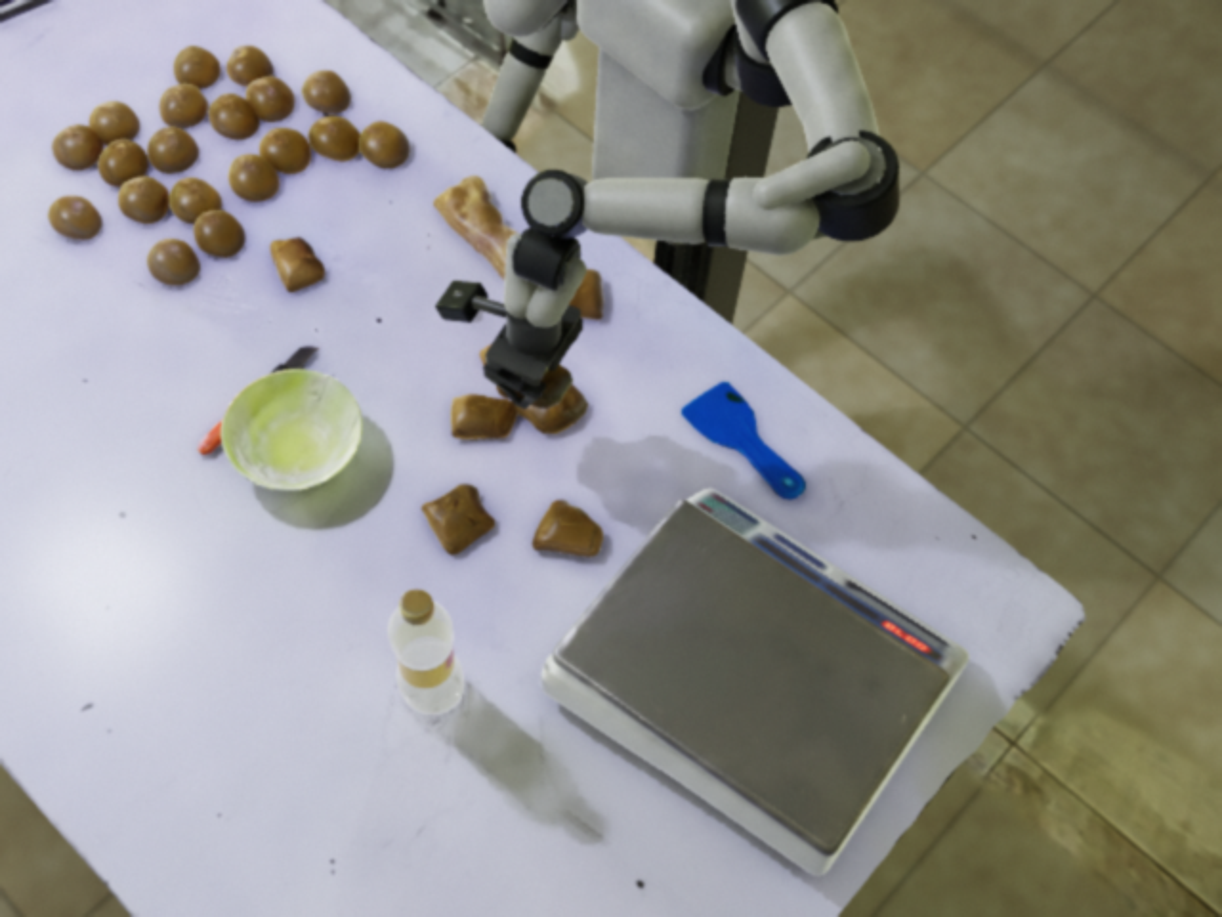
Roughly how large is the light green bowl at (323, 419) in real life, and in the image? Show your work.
Real size ≈ 15.9 cm
Edges: (221, 429), (362, 429)
Apparent size = 362 − 221 = 141 px
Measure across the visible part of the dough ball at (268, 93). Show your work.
Real size ≈ 6.2 cm
Edges: (258, 78), (284, 118)
Apparent size = √((284 − 258)² + (118 − 78)²) = 48 px
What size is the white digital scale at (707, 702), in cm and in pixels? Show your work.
Real size ≈ 34.4 cm
Edges: (614, 577), (897, 767)
Apparent size = √((897 − 614)² + (767 − 577)²) = 341 px
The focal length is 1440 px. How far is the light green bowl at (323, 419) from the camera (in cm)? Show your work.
Distance = focal length × real size ÷ apparent size = 1440 × 15.9 ÷ 141 = 162.4 cm
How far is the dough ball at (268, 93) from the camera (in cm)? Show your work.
Distance = focal length × real size ÷ apparent size = 1440 × 6.2 ÷ 48 = 186.0 cm
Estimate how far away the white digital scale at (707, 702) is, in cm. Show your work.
Distance = focal length × real size ÷ apparent size = 1440 × 34.4 ÷ 341 = 145.3 cm
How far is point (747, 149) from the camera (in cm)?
192.3
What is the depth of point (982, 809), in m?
2.476
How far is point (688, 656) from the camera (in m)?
1.469
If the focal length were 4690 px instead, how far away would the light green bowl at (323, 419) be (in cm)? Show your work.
Distance = focal length × real size ÷ apparent size = 4690 × 15.9 ÷ 141 = 528.9 cm
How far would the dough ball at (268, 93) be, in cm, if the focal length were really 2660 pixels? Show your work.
Distance = focal length × real size ÷ apparent size = 2660 × 6.2 ÷ 48 = 343.6 cm
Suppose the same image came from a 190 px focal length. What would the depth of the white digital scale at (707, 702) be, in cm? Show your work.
Distance = focal length × real size ÷ apparent size = 190 × 34.4 ÷ 341 = 19.2 cm
